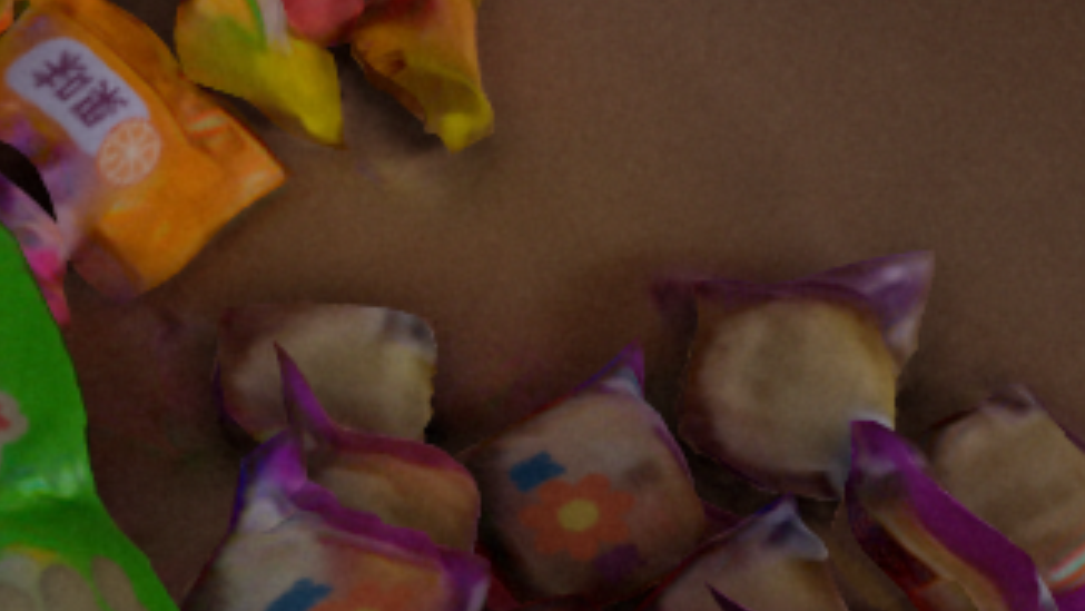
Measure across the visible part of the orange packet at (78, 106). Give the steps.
Actual size ≈ 6.2 cm
Edge pixels: (7, 30), (206, 243)
Size in the image = √((206 − 7)² + (243 − 30)²) = 291 px
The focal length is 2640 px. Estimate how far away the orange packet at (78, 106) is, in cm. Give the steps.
Depth = focal length × actual size ÷ size in the image = 2640 × 6.2 ÷ 291 = 56.2 cm
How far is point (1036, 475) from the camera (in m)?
0.522
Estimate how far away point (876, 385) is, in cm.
53.3
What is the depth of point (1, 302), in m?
0.499
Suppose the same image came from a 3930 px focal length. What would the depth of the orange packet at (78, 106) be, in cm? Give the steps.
Depth = focal length × actual size ÷ size in the image = 3930 × 6.2 ÷ 291 = 83.7 cm
